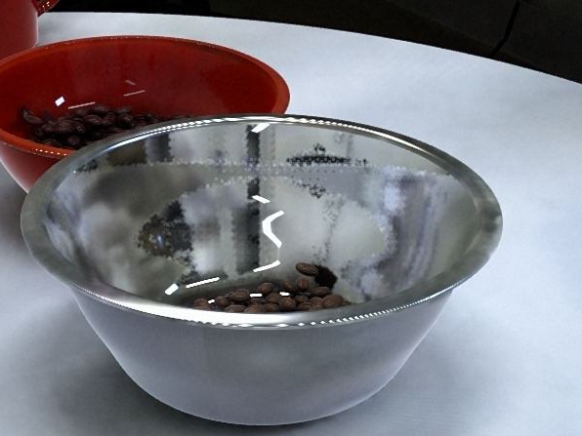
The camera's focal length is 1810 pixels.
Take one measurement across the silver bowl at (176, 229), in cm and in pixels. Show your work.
Actual size ≈ 17.0 cm
Edge pixels: (46, 269), (480, 269)
Apparent size = 480 − 46 = 434 px
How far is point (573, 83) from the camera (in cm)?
108.3
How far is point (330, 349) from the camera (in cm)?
69.9
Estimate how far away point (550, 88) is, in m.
1.08
